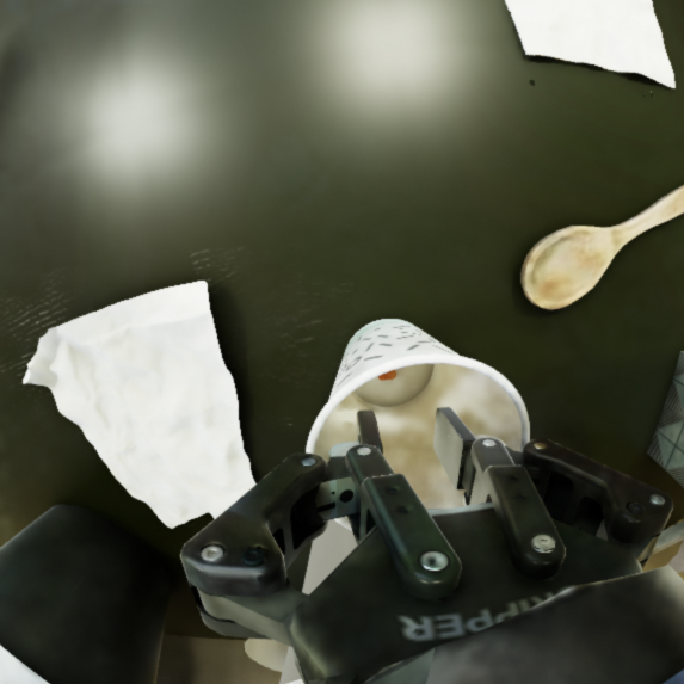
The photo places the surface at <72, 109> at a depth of 0.183 meters.
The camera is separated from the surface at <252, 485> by 0.264 meters.
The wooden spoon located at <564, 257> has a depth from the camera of 0.213 meters.
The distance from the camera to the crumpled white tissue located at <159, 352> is 0.233 meters.
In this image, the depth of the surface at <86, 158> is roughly 0.196 meters.
